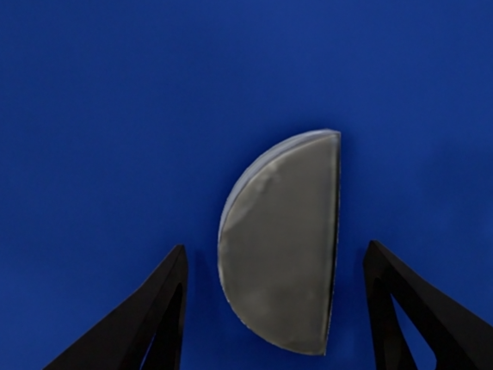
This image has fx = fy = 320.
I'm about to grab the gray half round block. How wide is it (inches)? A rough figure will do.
2 inches
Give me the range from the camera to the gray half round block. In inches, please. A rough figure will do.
5 inches
